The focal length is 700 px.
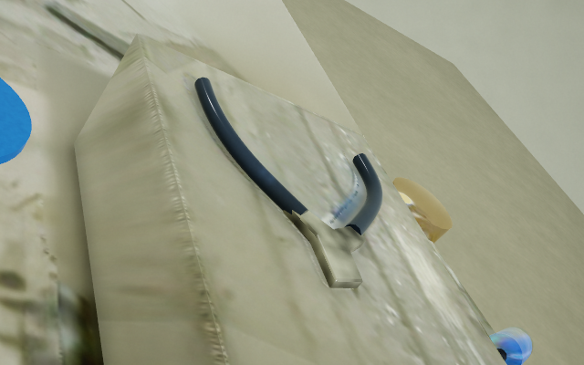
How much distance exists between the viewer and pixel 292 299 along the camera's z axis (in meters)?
0.271

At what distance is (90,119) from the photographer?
398 millimetres

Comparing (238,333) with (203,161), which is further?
(203,161)

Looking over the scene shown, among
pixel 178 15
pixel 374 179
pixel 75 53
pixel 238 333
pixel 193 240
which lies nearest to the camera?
pixel 238 333

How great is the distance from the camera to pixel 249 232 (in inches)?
11.41

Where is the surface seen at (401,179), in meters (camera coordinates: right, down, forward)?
(0.096, -0.003, 0.608)

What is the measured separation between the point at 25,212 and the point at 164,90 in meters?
0.091

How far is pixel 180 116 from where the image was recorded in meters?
0.333

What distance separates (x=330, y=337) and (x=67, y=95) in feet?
0.875

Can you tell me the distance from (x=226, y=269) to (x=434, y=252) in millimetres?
164

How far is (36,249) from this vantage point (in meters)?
0.328

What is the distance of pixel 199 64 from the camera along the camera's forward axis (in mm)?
395

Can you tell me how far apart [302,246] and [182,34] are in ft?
1.288

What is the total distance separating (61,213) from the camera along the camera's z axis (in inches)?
14.10

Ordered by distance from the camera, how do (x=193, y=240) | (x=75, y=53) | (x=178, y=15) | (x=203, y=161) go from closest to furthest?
(x=193, y=240), (x=203, y=161), (x=75, y=53), (x=178, y=15)

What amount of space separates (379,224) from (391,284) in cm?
5.1

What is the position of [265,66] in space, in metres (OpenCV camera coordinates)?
(-0.027, -0.119, 0.714)

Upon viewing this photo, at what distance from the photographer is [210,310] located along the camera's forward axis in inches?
9.36

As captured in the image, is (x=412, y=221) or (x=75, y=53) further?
(x=75, y=53)

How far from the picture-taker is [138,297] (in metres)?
0.291

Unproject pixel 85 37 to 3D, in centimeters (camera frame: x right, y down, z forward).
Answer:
(-15.5, -10.9, 52.4)

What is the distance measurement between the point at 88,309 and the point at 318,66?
1.814 ft

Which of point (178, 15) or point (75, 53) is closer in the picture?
point (75, 53)
